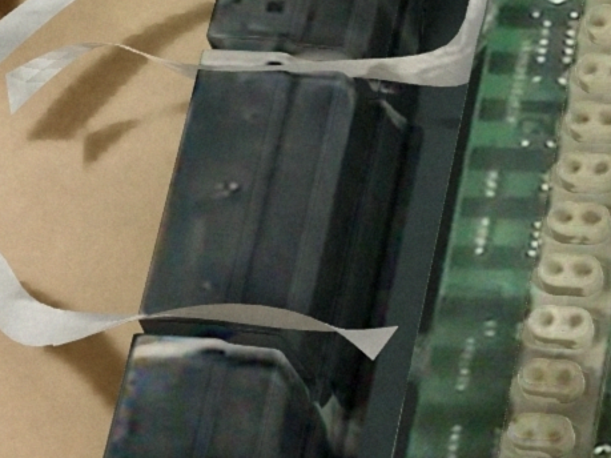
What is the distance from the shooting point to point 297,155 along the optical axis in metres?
0.89

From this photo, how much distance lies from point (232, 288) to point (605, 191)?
88 mm

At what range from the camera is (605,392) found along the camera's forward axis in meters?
0.83

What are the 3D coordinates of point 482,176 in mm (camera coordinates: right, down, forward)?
(41, -12, 870)

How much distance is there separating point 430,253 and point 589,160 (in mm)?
63

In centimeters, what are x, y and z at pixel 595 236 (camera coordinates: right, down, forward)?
(6.5, 0.2, 84.8)

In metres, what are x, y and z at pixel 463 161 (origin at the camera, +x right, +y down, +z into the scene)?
(0.037, -0.016, 0.873)

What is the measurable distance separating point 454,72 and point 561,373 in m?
0.10

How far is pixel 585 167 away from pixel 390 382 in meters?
0.07

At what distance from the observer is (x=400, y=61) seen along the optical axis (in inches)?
34.99

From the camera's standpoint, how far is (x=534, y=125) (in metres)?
0.87

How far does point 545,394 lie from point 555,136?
2.86 inches

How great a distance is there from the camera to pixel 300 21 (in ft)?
2.97

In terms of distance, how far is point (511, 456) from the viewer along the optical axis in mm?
824

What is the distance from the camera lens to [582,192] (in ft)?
2.82

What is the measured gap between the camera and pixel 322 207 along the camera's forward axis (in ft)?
2.90

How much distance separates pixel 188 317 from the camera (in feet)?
2.83
